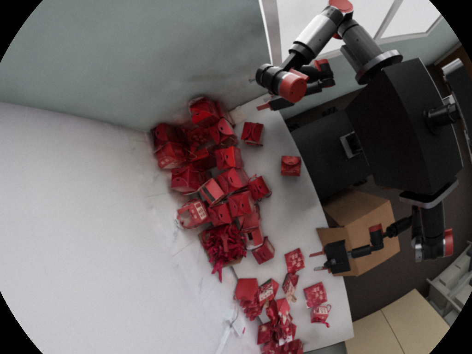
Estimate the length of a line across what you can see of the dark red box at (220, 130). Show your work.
Real span ≈ 12.0 cm
Edge pixels: (215, 122), (229, 143)
Apparent span = √((229 − 215)² + (143 − 122)²) = 25 px
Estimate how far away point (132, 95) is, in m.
0.49
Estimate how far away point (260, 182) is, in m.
0.82
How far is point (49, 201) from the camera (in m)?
0.27
